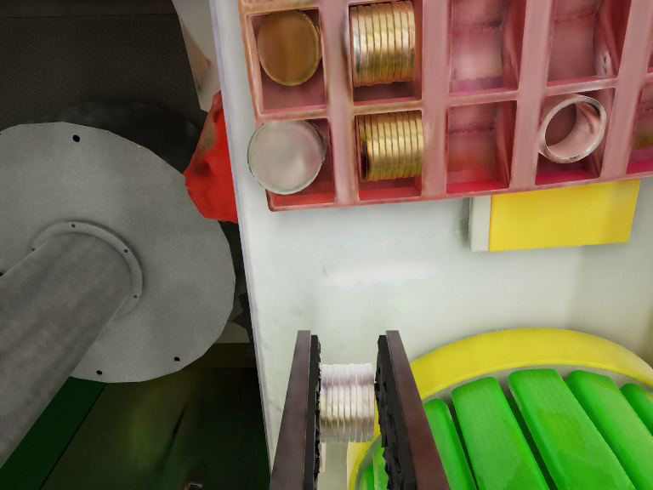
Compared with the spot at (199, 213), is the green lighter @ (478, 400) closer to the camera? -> Yep
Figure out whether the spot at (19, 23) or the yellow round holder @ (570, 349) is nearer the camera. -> The yellow round holder @ (570, 349)
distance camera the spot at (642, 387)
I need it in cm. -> 18.2 centimetres
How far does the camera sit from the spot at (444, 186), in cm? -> 13.9 centimetres
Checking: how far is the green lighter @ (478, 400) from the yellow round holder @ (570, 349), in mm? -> 44 millimetres
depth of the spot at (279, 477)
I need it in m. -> 0.094 metres
